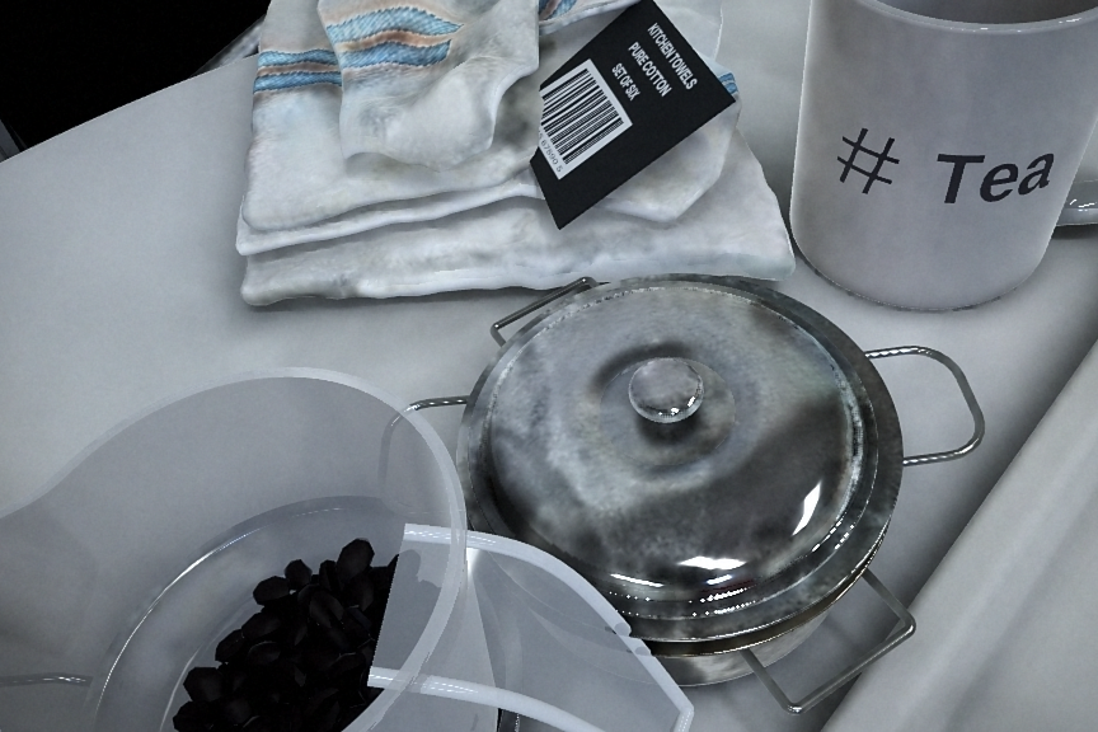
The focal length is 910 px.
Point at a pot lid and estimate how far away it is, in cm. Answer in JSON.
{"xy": [749, 428], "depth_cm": 19.8}
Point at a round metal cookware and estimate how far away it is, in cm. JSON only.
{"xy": [885, 507], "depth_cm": 19.3}
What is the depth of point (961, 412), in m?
0.257
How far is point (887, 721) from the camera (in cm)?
17.7
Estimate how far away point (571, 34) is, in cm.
31.5
